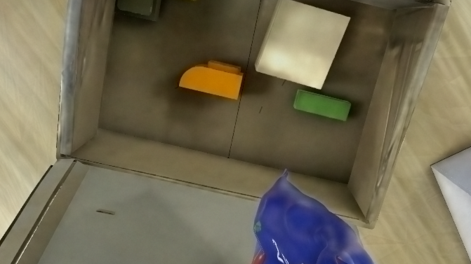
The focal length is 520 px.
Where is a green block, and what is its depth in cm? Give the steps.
Pixel: (316, 100)
Endpoints: (295, 98), (348, 111)
Size in the image = sqrt((348 - 295)^2 + (111 - 98)^2) = 55 px
Actual size: about 4.6 cm
Distance = focal length * actual size / size in the image = 520 * 4.6 / 55 = 43.5 cm
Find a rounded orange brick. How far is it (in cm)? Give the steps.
Pixel: (229, 78)
Endpoints: (186, 71), (240, 83)
Size in the image = sqrt((240 - 186)^2 + (83 - 71)^2) = 55 px
Actual size: about 4.4 cm
Distance = focal length * actual size / size in the image = 520 * 4.4 / 55 = 41.6 cm
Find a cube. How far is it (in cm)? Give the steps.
Pixel: (298, 54)
Endpoints: (288, 80), (315, 7)
Size in the image = sqrt((315 - 288)^2 + (80 - 7)^2) = 78 px
Actual size: about 5.5 cm
Distance = focal length * actual size / size in the image = 520 * 5.5 / 78 = 36.7 cm
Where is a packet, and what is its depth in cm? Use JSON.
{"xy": [326, 257], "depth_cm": 14.1}
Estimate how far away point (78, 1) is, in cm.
32.7
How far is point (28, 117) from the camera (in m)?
0.465
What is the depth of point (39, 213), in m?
0.305
